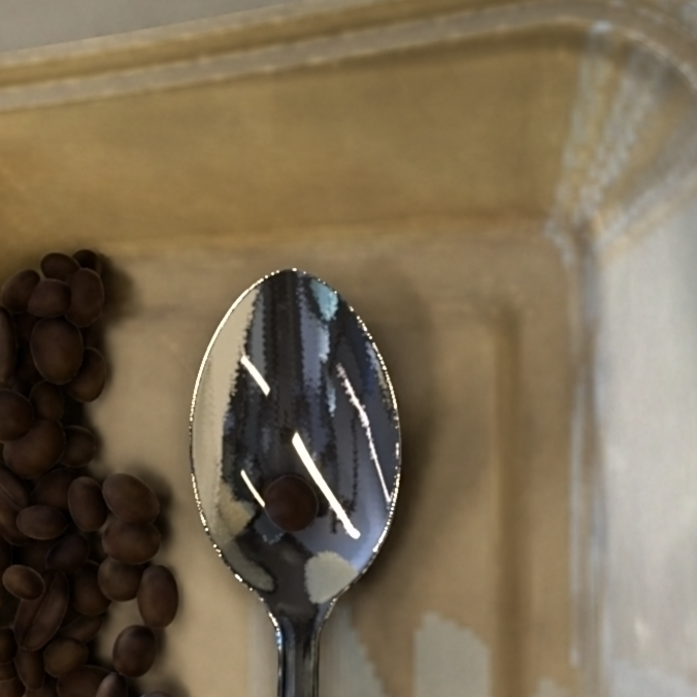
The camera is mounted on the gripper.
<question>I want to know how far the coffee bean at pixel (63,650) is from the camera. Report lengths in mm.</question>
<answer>175 millimetres or so.</answer>
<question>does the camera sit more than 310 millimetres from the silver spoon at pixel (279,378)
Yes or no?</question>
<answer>no</answer>
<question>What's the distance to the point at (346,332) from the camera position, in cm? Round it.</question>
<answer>I'd say 16 centimetres.</answer>
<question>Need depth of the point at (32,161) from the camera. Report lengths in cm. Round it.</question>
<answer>It's about 17 centimetres away.</answer>
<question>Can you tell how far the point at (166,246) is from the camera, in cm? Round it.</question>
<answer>I'd estimate 19 centimetres.</answer>
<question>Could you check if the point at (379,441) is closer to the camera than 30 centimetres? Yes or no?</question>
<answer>yes</answer>
